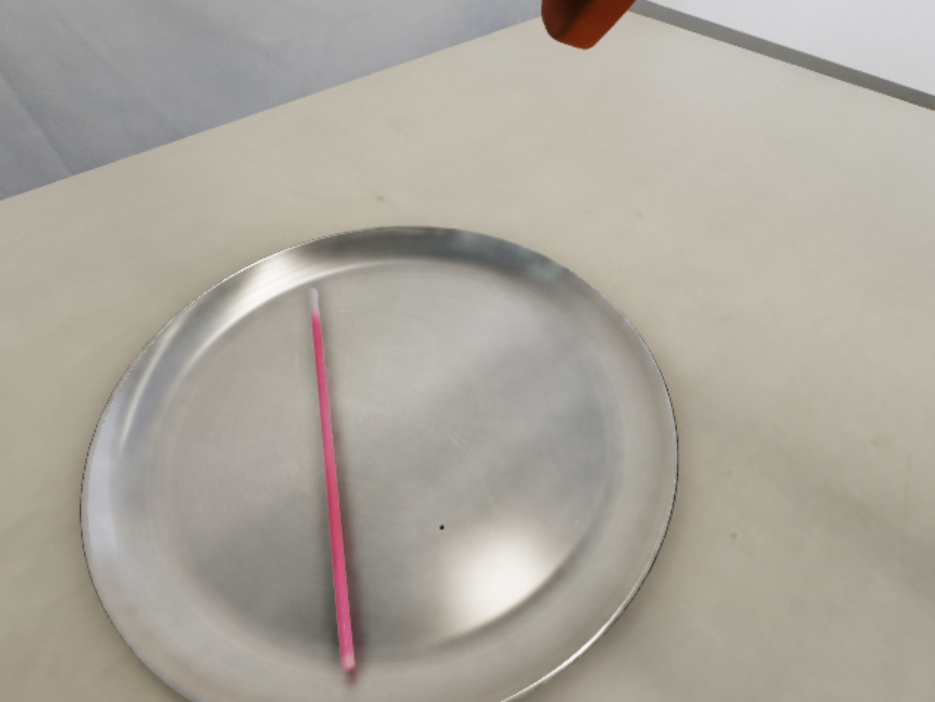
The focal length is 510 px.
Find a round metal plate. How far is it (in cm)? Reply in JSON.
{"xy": [223, 564], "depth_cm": 20.4}
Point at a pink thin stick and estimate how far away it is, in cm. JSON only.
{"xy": [347, 665], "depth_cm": 17.6}
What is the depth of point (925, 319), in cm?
29.2
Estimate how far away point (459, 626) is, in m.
0.19
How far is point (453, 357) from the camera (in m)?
0.27
